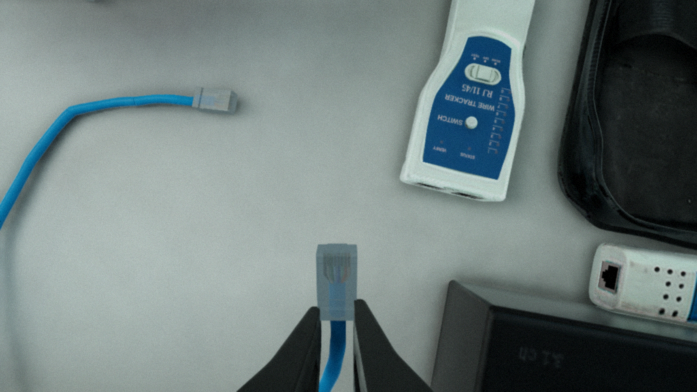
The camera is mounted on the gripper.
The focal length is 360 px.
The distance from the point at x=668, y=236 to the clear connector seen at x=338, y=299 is 0.211 m.
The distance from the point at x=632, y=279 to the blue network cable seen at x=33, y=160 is 0.326 m.
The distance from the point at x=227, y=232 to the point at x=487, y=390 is 0.151 m.
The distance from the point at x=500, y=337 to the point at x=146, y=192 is 0.196 m.
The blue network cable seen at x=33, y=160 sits 0.199 m from the camera.
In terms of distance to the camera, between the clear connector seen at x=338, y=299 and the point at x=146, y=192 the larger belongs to the point at x=146, y=192.
